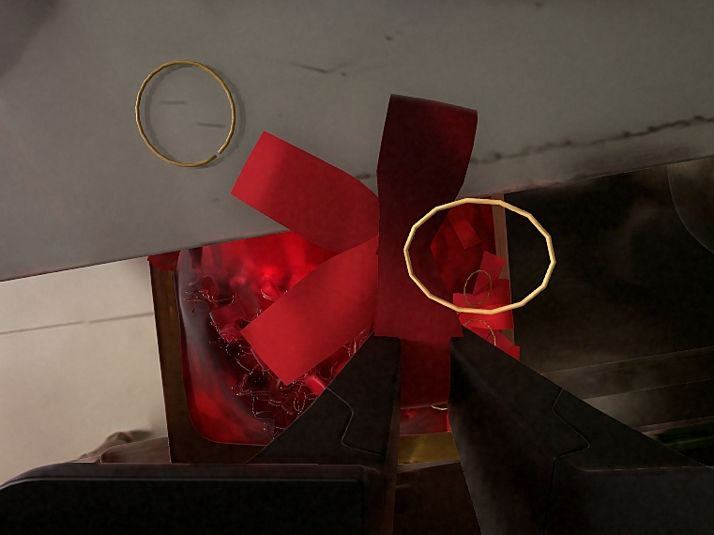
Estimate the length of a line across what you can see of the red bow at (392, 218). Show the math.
True size ≈ 5.9 cm
Endpoints: (386, 113), (404, 409)
Size in the image = √((404 - 386)² + (409 - 113)²) = 297 px
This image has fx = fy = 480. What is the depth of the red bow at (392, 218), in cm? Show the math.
Depth = focal length × true size / size in the image = 480 × 5.9 / 297 = 9.5 cm
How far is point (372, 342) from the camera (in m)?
0.093
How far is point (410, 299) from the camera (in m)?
0.097
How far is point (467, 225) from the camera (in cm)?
33.7
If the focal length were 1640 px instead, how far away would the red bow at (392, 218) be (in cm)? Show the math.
Depth = focal length × true size / size in the image = 1640 × 5.9 / 297 = 32.6 cm
